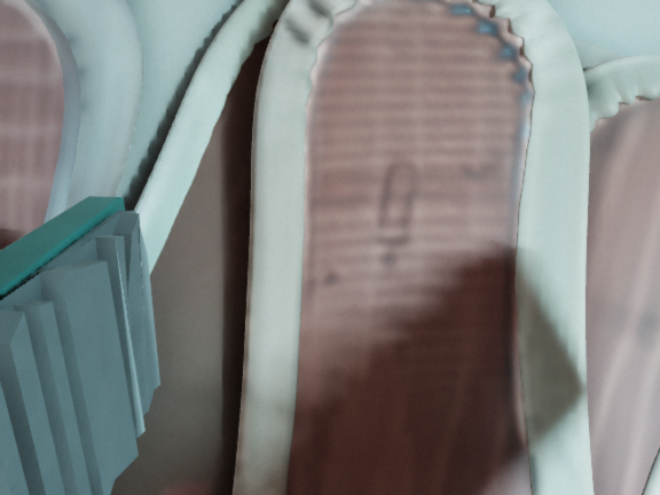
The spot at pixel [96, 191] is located 6.2 cm from the end effector's fingertips.
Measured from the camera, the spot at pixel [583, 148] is 11.1 cm away.
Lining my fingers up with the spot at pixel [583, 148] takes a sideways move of 2.6 cm to the right.
